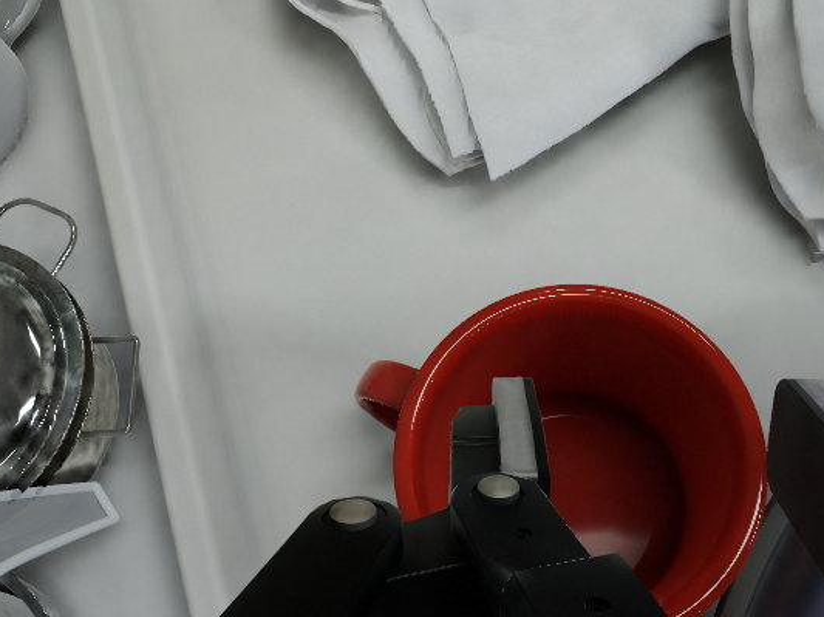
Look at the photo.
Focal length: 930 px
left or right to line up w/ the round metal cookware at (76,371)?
left
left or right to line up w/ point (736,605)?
right
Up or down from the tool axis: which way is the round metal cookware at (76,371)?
down
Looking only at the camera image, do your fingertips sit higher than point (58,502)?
Yes.
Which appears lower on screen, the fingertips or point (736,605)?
Point (736,605).
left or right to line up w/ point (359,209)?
left
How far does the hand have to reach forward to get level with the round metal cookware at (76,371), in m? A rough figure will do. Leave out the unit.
0.12
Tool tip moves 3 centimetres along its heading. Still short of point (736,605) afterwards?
Yes.
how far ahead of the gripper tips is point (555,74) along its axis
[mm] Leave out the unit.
187
